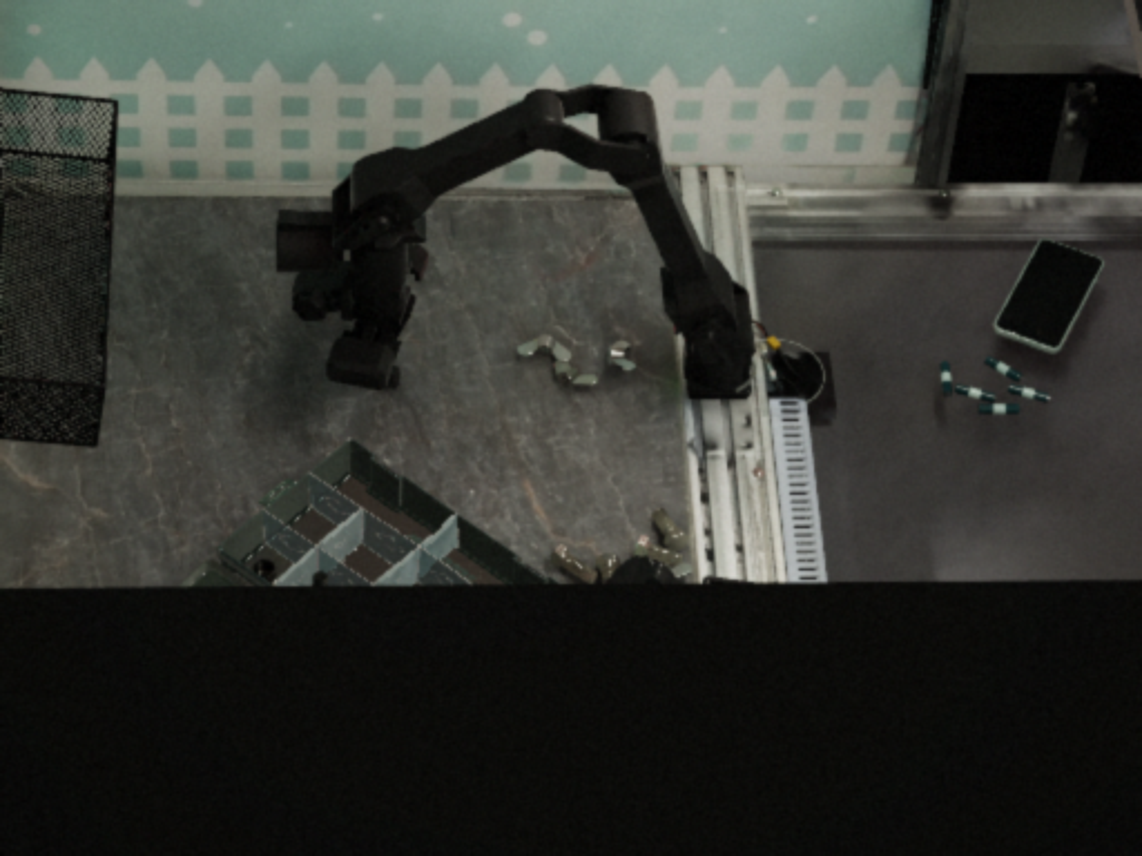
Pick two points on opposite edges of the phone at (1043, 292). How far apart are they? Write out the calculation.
Physical size ~ 7.7 cm
Edge pixels: (1017, 278), (1079, 311)
Size in pixels = sqrt((1079 - 1017)**2 + (311 - 278)**2) = 70 px
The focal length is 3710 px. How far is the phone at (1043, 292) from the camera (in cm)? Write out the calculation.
Depth = focal length * physical size / size in pixels = 3710 * 7.7 / 70 = 408.1 cm
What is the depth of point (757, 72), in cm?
396.4
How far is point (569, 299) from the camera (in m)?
3.92
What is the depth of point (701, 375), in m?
3.82
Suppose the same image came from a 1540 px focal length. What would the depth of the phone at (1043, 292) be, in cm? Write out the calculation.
Depth = focal length * physical size / size in pixels = 1540 * 7.7 / 70 = 169.4 cm
